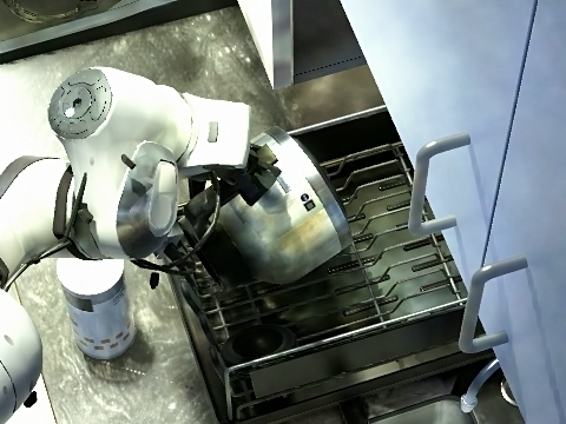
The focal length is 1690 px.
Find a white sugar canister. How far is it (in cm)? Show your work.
Pixel: (104, 323)
Endpoints: (68, 312), (130, 300)
Apparent span = sqrt((130 - 68)^2 + (312 - 300)^2) = 63 px
Real span ≈ 7.3 cm
Depth = focal length * real span / apparent span = 1690 * 7.3 / 63 = 195.8 cm
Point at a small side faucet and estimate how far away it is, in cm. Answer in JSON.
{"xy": [466, 404], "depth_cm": 192.6}
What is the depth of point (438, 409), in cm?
207.7
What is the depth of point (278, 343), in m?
1.962
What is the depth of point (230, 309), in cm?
208.0
